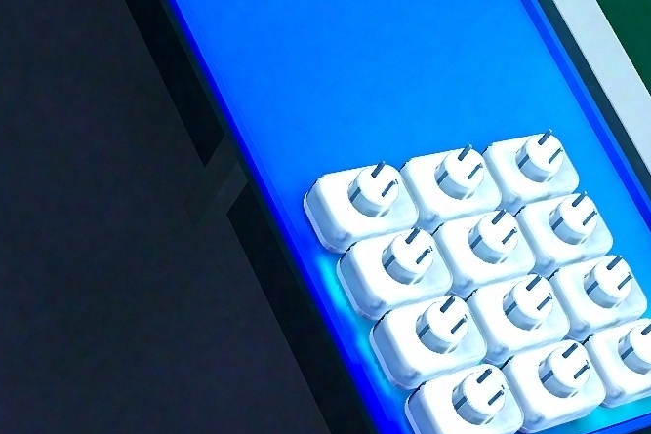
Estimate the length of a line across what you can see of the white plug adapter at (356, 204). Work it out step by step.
Actual span ~ 8.4 cm
Edges: (310, 222), (406, 187)
Span in the image = sqrt((406 - 310)**2 + (222 - 187)**2) = 102 px
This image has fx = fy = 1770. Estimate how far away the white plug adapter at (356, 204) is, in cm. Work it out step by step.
Depth = focal length * actual span / span in the image = 1770 * 8.4 / 102 = 145.8 cm
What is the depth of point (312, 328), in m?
2.297
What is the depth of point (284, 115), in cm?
144.0
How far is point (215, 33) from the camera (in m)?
1.452
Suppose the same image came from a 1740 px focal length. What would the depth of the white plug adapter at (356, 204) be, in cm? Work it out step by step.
Depth = focal length * actual span / span in the image = 1740 * 8.4 / 102 = 143.3 cm
